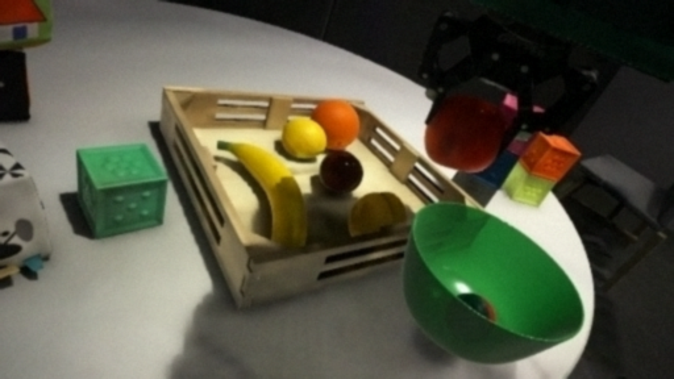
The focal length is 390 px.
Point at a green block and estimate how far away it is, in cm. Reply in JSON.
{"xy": [120, 199], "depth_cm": 31.4}
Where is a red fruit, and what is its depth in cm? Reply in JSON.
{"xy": [453, 130], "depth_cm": 36.8}
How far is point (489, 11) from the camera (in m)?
0.24
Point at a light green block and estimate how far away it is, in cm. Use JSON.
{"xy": [518, 188], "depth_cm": 62.6}
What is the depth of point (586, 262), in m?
0.55
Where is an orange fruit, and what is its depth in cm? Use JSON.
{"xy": [332, 116], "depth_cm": 52.1}
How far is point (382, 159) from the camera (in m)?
0.59
